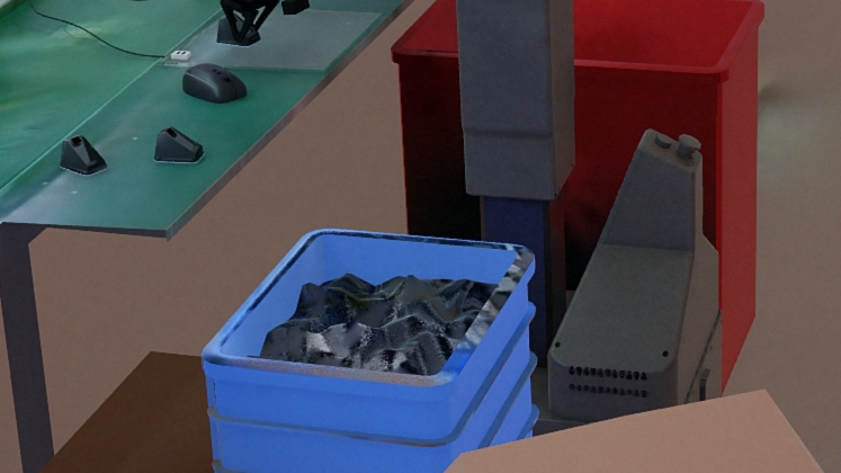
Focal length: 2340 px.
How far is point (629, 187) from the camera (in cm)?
391.4
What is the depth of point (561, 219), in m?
4.055
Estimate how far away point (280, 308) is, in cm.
326.7
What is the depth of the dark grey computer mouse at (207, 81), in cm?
394.7
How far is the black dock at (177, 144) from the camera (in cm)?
351.0
